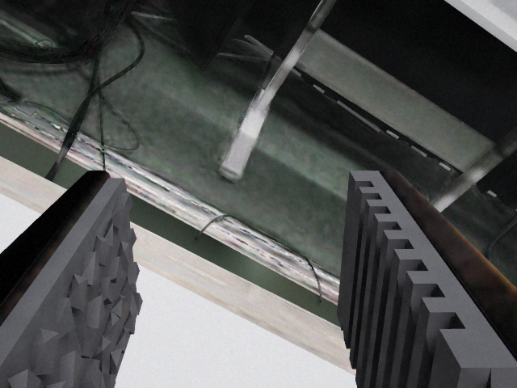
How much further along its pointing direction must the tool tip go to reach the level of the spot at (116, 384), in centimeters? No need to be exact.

17 cm.

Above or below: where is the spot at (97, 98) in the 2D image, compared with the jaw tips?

Above.

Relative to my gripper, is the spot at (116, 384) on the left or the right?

Left.

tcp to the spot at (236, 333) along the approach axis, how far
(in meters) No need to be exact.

0.23 m.

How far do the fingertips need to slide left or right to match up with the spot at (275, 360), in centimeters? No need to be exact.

2 cm right.

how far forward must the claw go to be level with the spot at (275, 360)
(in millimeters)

226 mm.

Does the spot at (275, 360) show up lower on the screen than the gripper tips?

Yes.

